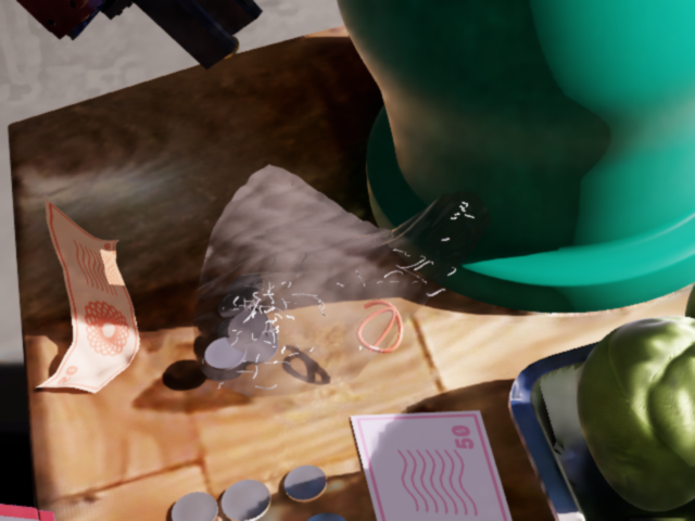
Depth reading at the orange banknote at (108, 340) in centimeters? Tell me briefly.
Around 83.6 cm.

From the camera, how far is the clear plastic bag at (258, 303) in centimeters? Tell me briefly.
Around 80.6 cm.

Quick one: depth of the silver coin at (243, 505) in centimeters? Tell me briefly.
Close to 73.8 cm.

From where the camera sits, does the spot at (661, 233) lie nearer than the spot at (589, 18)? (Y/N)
N.

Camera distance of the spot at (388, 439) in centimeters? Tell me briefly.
The spot at (388, 439) sits about 75.8 cm away.

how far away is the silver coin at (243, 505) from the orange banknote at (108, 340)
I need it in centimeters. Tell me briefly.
Close to 15.5 cm.

